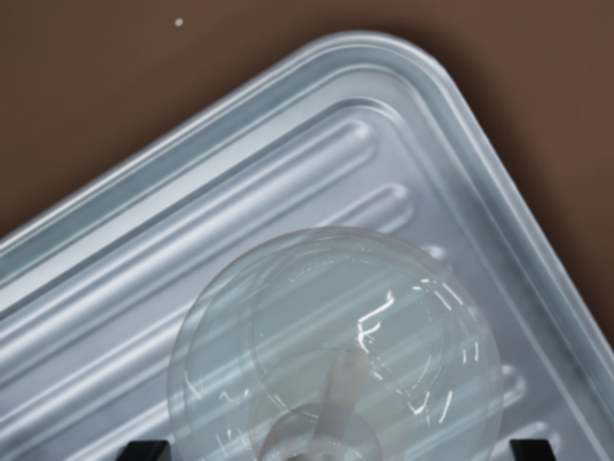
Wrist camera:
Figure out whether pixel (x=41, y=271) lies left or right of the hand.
Left

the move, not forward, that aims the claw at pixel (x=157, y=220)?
5.8 centimetres to the left, then 3.4 centimetres up

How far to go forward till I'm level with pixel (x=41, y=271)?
8.2 centimetres

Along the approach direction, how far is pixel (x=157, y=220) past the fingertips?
8.1 centimetres

